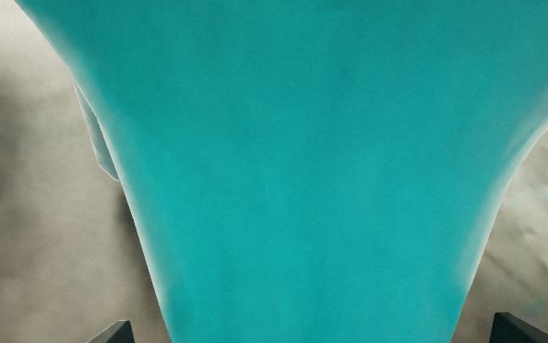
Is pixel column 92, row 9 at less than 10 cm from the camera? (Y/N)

Y

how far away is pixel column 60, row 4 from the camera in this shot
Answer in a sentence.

Pixel column 60, row 4 lies at roughly 6.2 cm from the camera.

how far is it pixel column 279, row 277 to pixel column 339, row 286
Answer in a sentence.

The segment joining pixel column 279, row 277 and pixel column 339, row 286 has a length of 0.9 cm.

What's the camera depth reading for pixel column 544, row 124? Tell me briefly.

Pixel column 544, row 124 is at a depth of 7.1 cm.

